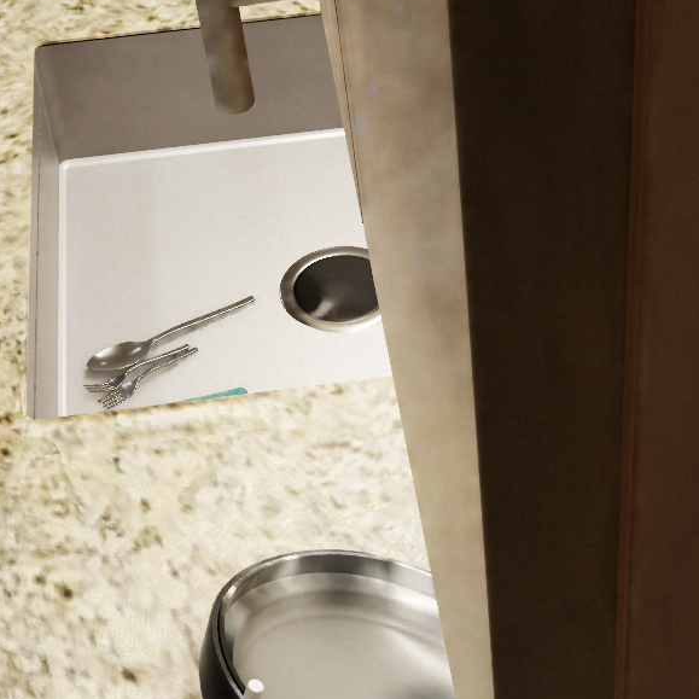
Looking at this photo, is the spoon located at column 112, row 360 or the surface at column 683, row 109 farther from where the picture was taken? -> the spoon located at column 112, row 360
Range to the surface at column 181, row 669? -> 1.084 meters
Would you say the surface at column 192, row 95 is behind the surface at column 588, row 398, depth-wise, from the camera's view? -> yes
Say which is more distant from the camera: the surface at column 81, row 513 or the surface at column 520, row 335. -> the surface at column 81, row 513
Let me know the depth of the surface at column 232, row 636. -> 0.958 meters
